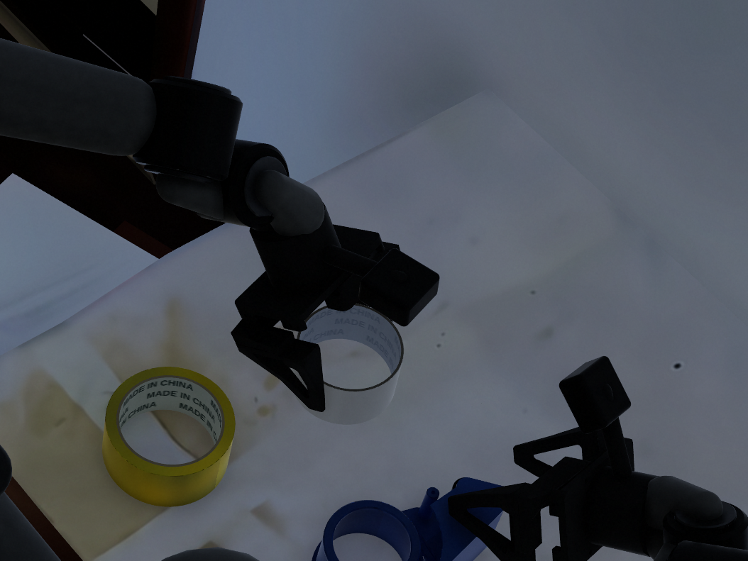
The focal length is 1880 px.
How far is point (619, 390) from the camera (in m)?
1.326
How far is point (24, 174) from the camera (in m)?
2.183
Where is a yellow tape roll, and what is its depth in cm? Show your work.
Pixel: (147, 476)
Edges: (153, 504), (181, 368)
Size in the image = √((181 − 153)² + (504 − 368)²) = 139 px
Actual size ≈ 10.5 cm
Depth = focal length × actual size ÷ size in the image = 1880 × 10.5 ÷ 139 = 142.0 cm
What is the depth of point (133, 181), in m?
2.210
